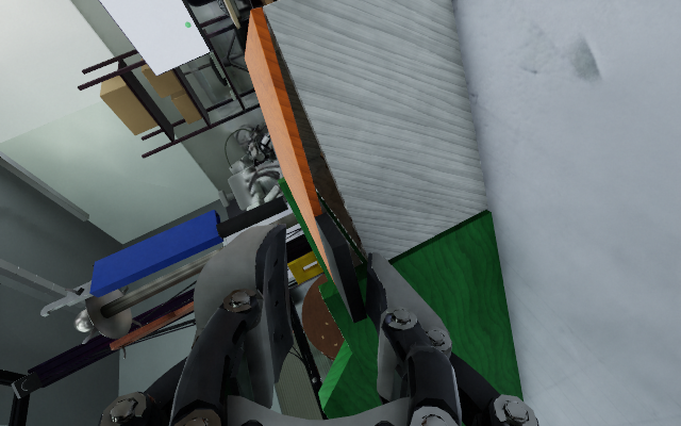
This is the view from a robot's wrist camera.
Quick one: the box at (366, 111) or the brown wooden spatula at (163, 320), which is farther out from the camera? brown wooden spatula
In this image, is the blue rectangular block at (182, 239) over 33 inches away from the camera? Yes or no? no
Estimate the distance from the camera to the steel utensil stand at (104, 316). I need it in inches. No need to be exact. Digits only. 17
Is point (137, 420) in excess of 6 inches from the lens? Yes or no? no
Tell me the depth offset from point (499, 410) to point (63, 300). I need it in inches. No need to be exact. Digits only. 13
